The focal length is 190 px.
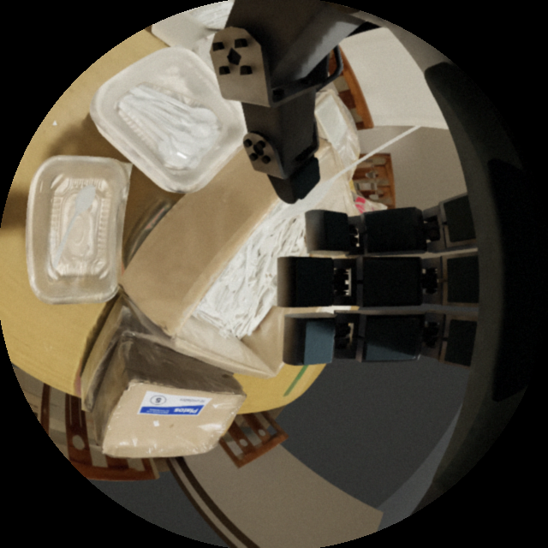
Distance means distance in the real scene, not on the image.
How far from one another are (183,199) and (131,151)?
0.276 ft

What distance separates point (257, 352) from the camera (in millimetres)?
325

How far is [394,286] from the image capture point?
84mm

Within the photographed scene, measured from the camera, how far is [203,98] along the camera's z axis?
0.164 meters

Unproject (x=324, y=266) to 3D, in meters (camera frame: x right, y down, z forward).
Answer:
(0.024, -0.003, 0.089)

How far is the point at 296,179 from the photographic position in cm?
8.6

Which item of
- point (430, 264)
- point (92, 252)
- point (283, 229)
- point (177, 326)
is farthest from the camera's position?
point (283, 229)

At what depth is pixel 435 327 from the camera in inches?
3.10

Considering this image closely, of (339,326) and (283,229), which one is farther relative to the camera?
(283,229)

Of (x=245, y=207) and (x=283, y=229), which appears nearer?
(x=245, y=207)

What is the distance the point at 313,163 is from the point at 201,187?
0.497 ft

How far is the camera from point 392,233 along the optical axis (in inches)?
3.74

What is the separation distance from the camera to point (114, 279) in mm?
191

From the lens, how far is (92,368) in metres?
0.164

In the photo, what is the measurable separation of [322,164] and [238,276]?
0.225 meters

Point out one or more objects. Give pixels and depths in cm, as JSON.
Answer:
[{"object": "chair", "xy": [266, 444], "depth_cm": 60.3}, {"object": "clear container", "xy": [101, 250], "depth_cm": 18.9}, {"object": "spoons", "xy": [164, 122], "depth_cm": 14.2}]

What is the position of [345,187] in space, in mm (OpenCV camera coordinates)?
(113, -138, 268)

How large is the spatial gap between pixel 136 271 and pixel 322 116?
41.6 centimetres
